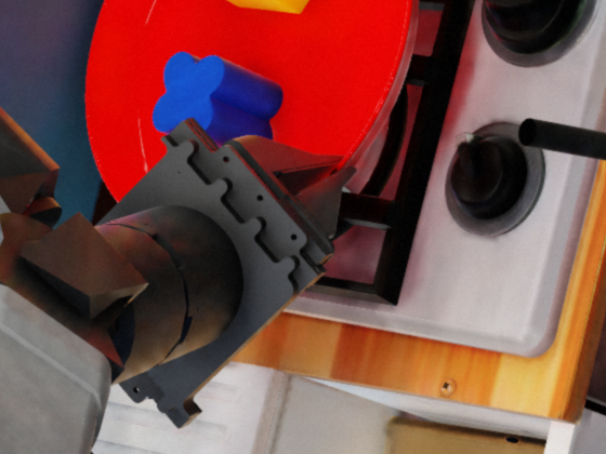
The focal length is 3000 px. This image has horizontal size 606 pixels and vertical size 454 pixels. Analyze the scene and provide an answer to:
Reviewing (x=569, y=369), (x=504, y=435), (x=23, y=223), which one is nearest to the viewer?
(x=23, y=223)

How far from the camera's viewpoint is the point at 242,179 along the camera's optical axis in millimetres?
1149

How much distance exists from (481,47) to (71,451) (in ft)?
1.372

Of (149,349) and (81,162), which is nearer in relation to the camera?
(149,349)

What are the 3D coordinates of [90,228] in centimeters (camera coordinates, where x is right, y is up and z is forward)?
(-7.3, -0.1, 103.4)

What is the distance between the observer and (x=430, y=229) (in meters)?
1.282

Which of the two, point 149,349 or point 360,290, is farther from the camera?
point 360,290

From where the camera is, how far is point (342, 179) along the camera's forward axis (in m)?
1.212

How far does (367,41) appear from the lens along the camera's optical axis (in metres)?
1.259

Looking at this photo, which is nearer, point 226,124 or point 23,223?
point 23,223

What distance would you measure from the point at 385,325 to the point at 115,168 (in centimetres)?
13.9

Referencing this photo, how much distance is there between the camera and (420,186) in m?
1.287

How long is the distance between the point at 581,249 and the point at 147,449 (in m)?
0.245

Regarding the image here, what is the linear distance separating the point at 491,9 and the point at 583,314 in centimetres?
13.8

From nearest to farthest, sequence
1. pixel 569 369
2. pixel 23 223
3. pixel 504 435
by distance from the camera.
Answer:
pixel 23 223 → pixel 569 369 → pixel 504 435

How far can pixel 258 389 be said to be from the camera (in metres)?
1.341

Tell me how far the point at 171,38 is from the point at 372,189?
122mm

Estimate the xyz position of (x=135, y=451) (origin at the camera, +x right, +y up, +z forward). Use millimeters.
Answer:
(-77, -104, 1381)

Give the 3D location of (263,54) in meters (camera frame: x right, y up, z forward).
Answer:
(-0.017, 0.074, 1.291)

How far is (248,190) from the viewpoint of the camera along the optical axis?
45.23 inches

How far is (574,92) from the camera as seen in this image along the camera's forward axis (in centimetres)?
125.4

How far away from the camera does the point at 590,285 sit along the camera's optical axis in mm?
1239

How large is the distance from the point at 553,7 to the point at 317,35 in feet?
0.332
